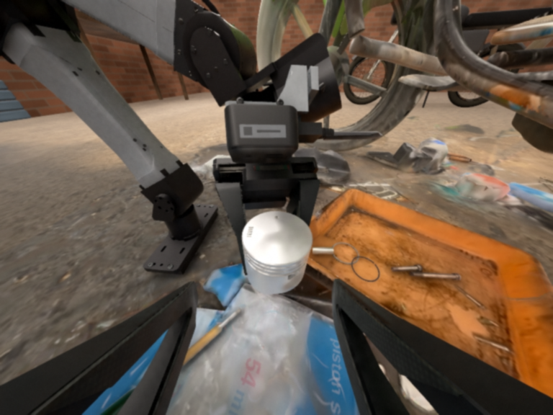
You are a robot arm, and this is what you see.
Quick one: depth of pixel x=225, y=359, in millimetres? Roughly 218 millimetres.
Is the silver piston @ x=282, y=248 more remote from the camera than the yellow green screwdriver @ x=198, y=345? No.
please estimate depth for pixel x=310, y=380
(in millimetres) Roughly 202 millimetres from the viewpoint.
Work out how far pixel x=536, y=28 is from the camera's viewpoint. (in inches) Roughly 4.7 inches.
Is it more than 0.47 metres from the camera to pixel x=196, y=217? No.
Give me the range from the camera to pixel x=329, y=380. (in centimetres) About 20.2 centimetres from the camera.
